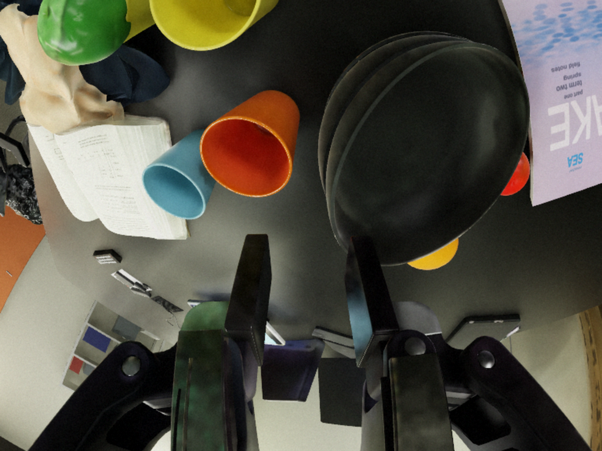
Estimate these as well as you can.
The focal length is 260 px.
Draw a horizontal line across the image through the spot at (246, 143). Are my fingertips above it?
no
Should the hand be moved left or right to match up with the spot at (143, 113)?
left
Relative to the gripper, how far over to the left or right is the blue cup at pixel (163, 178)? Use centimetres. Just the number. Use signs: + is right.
-16.1
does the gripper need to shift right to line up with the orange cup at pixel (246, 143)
no
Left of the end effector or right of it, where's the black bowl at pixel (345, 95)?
right
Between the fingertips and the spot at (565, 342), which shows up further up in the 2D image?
the fingertips
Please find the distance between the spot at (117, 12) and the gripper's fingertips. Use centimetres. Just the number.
19.3
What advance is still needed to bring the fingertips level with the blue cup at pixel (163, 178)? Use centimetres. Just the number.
18.4
